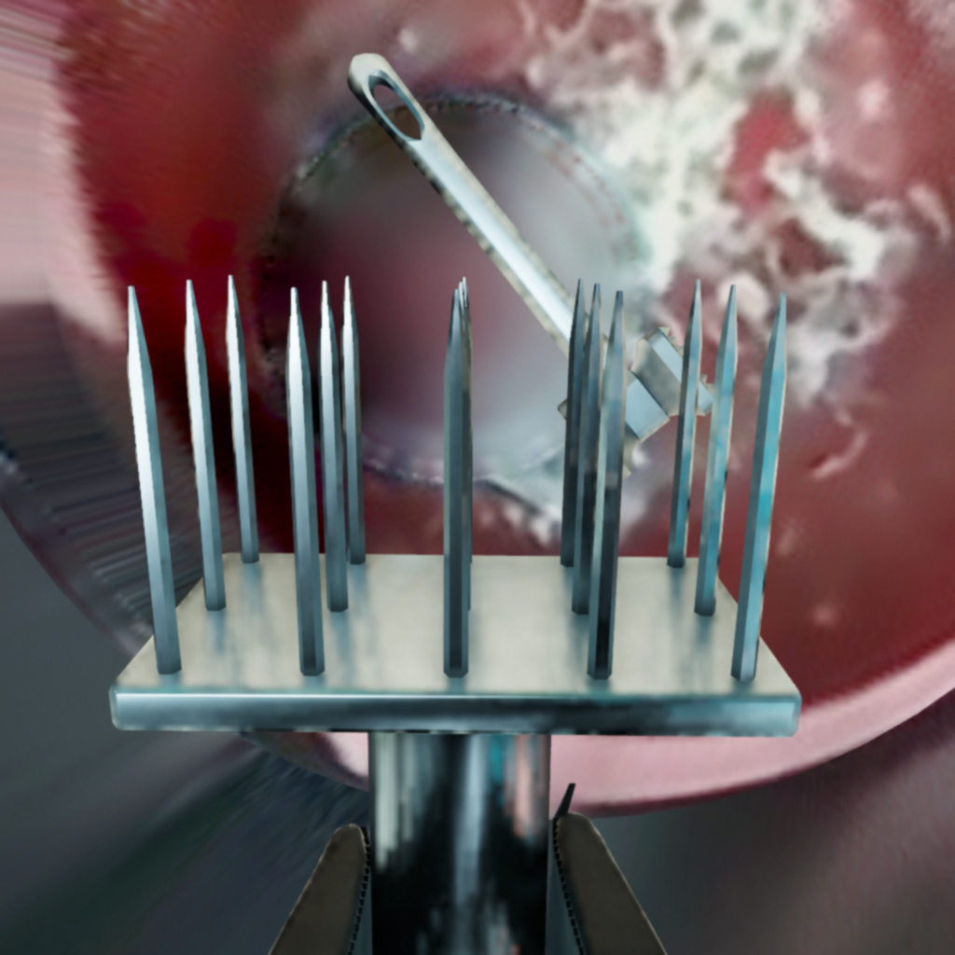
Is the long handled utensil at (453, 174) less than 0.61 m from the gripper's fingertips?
Yes.
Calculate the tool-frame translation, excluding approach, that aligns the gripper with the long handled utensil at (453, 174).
Left: 0.006 m; up: 0.029 m.
